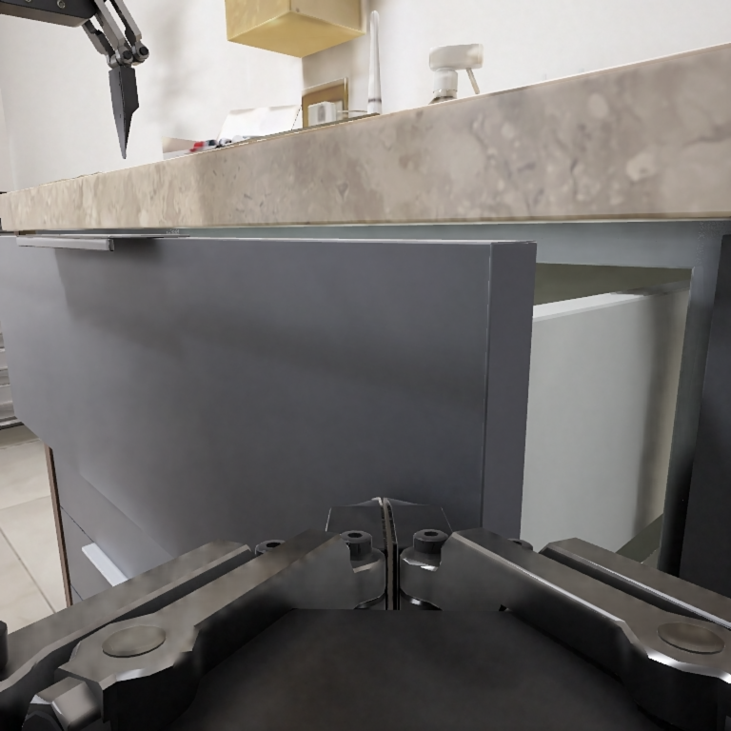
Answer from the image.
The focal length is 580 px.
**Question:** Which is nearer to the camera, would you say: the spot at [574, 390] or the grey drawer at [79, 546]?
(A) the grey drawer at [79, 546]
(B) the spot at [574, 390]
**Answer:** B

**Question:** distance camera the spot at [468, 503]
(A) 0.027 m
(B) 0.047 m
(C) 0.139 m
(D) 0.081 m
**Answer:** C

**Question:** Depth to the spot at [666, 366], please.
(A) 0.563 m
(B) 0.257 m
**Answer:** B

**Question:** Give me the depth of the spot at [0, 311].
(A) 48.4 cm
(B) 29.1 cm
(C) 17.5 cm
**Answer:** A

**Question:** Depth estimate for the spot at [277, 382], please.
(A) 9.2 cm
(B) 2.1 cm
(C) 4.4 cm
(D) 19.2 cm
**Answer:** D

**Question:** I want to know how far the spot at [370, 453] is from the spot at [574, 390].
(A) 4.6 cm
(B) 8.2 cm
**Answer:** B

